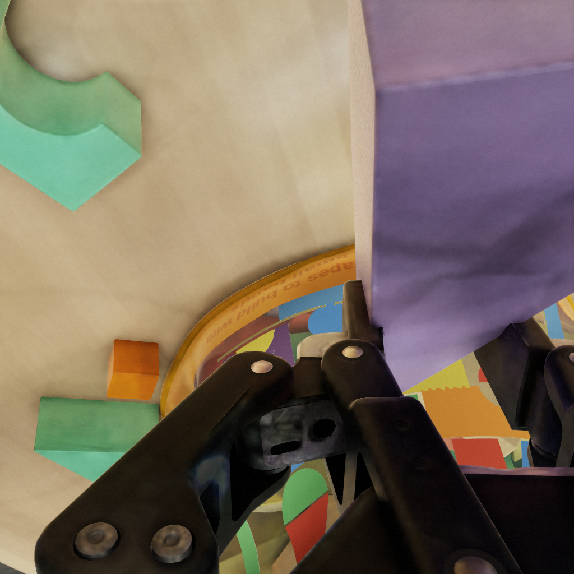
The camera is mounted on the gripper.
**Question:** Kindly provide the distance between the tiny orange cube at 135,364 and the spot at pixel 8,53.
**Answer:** around 7.0 in

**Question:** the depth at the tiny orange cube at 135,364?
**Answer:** around 13.2 in

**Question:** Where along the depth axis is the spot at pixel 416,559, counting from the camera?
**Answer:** around 2.8 in

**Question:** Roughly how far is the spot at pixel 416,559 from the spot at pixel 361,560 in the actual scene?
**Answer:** around 0.4 in

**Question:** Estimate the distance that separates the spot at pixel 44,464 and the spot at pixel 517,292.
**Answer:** around 15.6 in

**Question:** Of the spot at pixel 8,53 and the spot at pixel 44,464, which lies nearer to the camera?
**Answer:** the spot at pixel 8,53

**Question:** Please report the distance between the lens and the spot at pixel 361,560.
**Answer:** around 3.1 in

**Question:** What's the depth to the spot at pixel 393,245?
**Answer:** around 4.1 in

